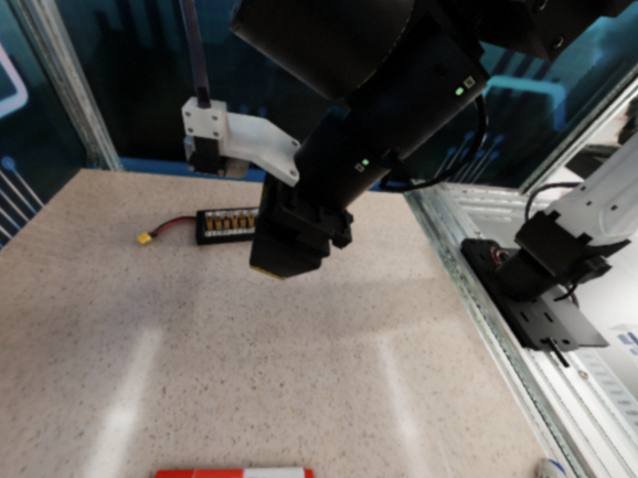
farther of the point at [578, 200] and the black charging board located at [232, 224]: the black charging board located at [232, 224]
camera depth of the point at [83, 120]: 0.403 m
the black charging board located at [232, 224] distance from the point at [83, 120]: 0.353 m
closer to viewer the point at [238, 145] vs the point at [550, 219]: the point at [238, 145]
